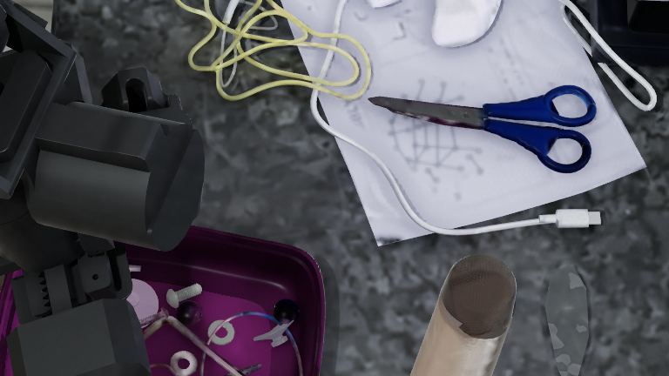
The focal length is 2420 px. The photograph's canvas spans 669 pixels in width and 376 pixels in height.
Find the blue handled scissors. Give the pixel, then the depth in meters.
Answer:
[468,117], 1.359 meters

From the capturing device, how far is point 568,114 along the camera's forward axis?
1372 millimetres

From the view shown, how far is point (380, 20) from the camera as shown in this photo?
1.388m

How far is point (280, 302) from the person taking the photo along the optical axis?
4.224 feet

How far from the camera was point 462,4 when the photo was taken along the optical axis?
137.8cm

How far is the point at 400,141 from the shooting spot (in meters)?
1.354

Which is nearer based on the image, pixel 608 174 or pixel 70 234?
pixel 70 234

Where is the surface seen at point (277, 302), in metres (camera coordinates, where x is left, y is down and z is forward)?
(0.031, 0.062, 1.303)

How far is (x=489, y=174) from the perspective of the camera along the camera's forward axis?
1.351m

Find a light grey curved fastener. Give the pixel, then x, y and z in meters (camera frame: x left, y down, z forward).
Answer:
(276, 337), at (0.031, 0.079, 1.284)

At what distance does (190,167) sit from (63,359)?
129 millimetres

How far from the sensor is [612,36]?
4.489 ft

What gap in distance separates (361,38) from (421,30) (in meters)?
0.035

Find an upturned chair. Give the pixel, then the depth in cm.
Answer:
(473, 299), 75.2 cm

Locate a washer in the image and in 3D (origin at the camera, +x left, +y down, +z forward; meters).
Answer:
(186, 355), at (0.078, 0.089, 1.282)

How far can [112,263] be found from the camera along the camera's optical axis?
46.57 inches

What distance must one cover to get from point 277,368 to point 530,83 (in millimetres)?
230

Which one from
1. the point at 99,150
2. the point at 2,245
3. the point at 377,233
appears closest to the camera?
the point at 99,150

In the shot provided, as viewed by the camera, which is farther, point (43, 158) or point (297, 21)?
point (297, 21)

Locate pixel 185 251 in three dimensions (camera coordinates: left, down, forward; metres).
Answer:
(0.080, 0.034, 1.303)

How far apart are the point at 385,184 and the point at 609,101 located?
14.2 cm
